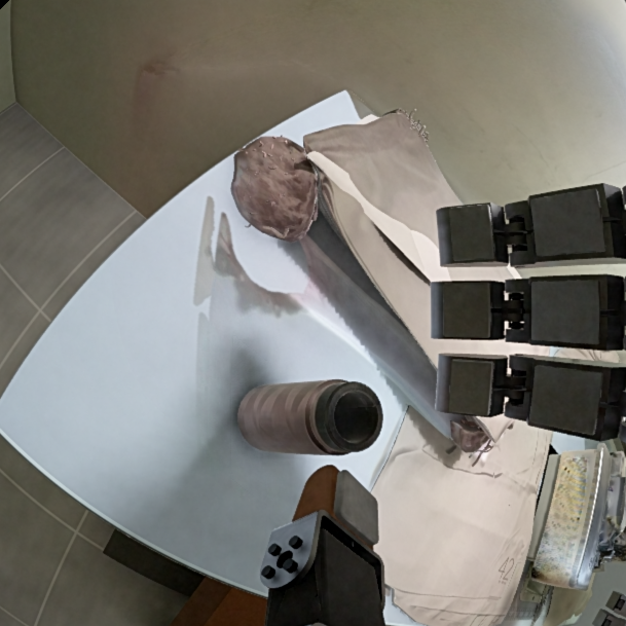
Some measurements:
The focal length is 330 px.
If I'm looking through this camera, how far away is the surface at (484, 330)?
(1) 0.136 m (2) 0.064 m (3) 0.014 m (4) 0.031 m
(1) 0.136 m

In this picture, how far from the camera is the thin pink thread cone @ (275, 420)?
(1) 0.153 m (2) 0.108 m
(1) 0.153 m

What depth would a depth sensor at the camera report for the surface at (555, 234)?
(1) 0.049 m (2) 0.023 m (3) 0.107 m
(3) 0.107 m

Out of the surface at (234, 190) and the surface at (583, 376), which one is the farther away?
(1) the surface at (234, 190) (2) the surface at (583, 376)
(1) the surface at (234, 190)

